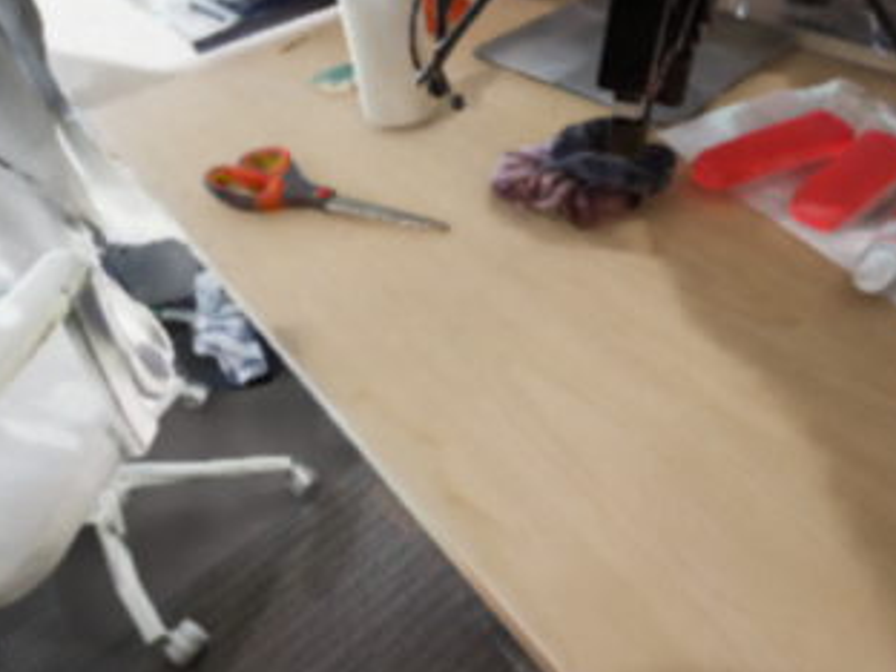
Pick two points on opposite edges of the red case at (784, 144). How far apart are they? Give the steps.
Actual span ~ 12.1 cm
Edge pixels: (692, 173), (849, 125)
Span in the image = sqrt((849 - 692)**2 + (173 - 125)**2) = 164 px
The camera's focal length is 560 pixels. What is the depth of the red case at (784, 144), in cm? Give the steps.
Distance from the camera = focal length * actual span / span in the image = 560 * 12.1 / 164 = 41.3 cm
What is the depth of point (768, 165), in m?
0.394
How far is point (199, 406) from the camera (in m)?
1.273
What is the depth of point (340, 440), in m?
1.195
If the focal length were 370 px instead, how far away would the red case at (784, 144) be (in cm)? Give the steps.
Distance from the camera = focal length * actual span / span in the image = 370 * 12.1 / 164 = 27.3 cm
